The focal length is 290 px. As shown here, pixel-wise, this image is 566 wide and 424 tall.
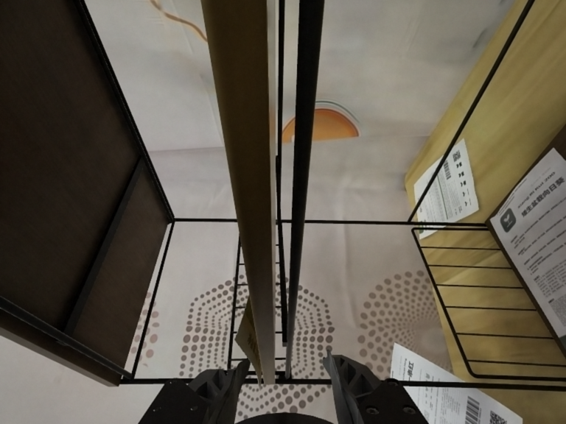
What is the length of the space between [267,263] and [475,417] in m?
0.351

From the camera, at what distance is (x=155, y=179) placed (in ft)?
1.043

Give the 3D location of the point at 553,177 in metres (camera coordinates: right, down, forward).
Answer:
(0.261, -0.034, 0.282)

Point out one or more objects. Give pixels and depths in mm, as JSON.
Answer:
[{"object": "rack", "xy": [71, 173], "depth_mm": 196}]

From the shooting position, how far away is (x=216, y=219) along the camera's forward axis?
37.6 cm

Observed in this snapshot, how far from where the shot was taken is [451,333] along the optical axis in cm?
48.1

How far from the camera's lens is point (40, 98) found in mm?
170

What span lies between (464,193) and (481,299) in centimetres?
15.4

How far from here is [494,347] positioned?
38.5 cm

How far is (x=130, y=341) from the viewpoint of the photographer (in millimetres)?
274

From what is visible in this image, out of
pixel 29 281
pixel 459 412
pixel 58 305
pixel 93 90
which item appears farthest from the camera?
pixel 459 412

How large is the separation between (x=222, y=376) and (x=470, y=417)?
298 mm

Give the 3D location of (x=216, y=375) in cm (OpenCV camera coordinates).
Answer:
(-3.9, 9.6, 17.2)

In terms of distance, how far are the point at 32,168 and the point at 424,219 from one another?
571 millimetres

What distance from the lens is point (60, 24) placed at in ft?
0.614

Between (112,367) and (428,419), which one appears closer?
(112,367)

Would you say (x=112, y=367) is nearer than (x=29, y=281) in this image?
No

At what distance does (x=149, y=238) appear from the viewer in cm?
31.5
